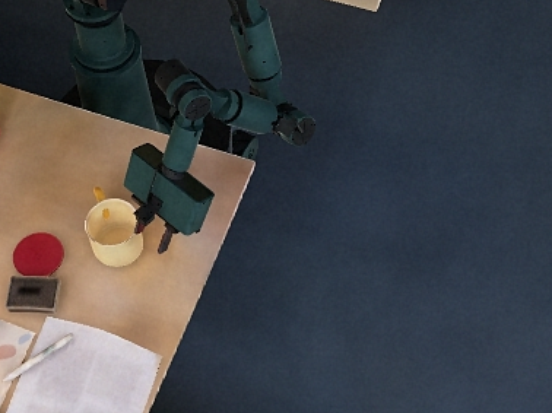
> Distance from the red round coaster at <50, 251> to the cream mug at <116, 235>? Tell me briefly.
Around 0.12 m.
> Quick one: the cream mug at <116, 235> or pixel <339, 378>, which is farther out from the camera? Tell me briefly.
Farther: pixel <339, 378>
> Guess how far pixel <254, 88> is from the lens. Answer in a sentence.
I'd estimate 1.71 m.
> From the camera, how far is the red round coaster at <50, 251>? Answer in a sentence.
The red round coaster at <50, 251> sits about 1.80 m away.
> How much extra depth does pixel <545, 174> have over pixel <151, 171>? Answer in a sentence.
Pixel <545, 174> sits 1.19 m further back.
> I want to know how far pixel <465, 8> is from the camera. Answer in a sentence.
It's 3.07 m away.
